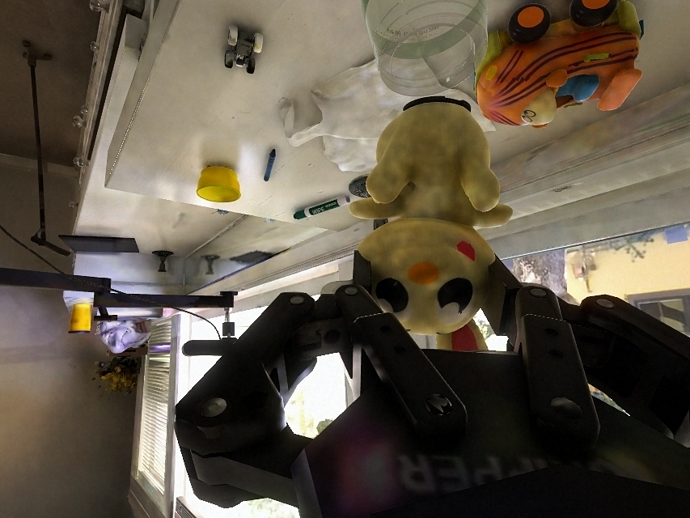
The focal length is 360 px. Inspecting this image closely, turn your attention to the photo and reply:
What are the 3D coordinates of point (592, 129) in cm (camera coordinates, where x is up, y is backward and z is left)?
(15.8, -43.8, -30.1)

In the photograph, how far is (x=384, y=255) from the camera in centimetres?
14.7

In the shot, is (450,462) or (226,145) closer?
(450,462)

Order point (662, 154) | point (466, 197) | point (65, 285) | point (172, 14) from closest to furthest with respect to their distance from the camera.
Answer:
point (466, 197)
point (172, 14)
point (662, 154)
point (65, 285)

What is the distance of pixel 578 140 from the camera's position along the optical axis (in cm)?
44.9

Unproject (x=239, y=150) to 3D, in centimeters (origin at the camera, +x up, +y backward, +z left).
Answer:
(13.6, -44.9, 13.4)

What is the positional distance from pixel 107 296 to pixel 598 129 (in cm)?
80.5

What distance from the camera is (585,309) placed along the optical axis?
0.379 ft

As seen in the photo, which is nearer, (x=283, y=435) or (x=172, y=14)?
(x=283, y=435)

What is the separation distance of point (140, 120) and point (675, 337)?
17.62 inches

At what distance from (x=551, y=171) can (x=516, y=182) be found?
0.044 meters

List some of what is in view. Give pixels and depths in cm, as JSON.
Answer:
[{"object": "green white marker", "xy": [339, 201], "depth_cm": 60.2}, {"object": "tiny toy buggy", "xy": [256, 43], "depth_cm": 27.6}, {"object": "yellow cup", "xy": [220, 188], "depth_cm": 51.6}, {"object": "dark flat rectangular panel", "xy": [120, 245], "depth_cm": 150.0}, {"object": "yellow plush toy", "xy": [421, 267], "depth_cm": 13.1}, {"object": "orange toy car", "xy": [551, 74], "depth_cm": 26.9}]

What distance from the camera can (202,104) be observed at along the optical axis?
358mm

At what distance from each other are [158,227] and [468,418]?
1.476 m

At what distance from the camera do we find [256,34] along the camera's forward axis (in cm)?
27.6

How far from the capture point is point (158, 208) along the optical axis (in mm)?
1164

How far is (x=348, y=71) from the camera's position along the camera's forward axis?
32.6cm

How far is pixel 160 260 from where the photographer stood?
1676mm
